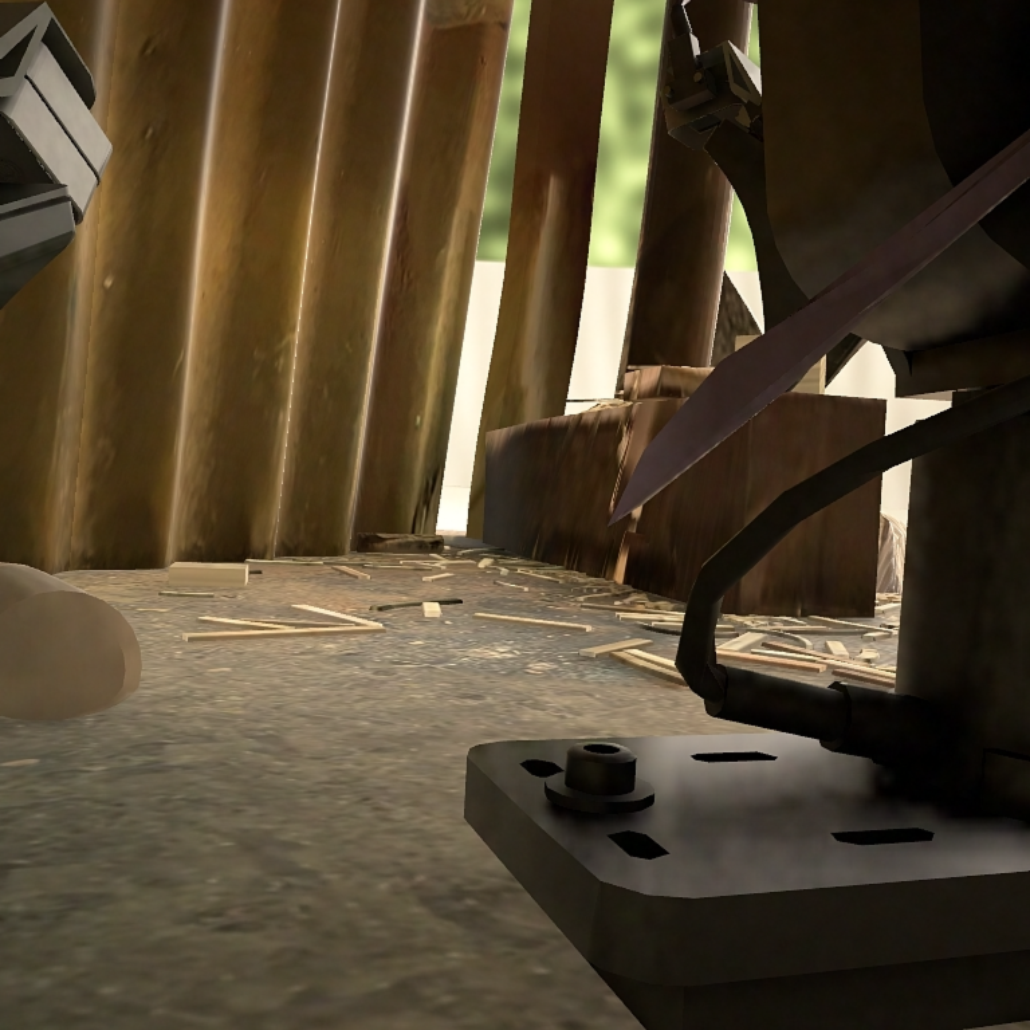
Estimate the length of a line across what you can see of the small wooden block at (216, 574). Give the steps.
Physical span ~ 3.7 cm
Opposite edges: (169, 573), (247, 575)
Span in pixels = sqrt((247 - 169)**2 + (575 - 573)**2) = 78 px
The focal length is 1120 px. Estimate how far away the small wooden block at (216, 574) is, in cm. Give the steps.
Depth = focal length * physical span / span in pixels = 1120 * 3.7 / 78 = 53.1 cm
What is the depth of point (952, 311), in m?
0.177
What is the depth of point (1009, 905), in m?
0.139
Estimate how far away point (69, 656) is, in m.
0.267
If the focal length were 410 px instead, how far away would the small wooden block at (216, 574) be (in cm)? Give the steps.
Depth = focal length * physical span / span in pixels = 410 * 3.7 / 78 = 19.4 cm
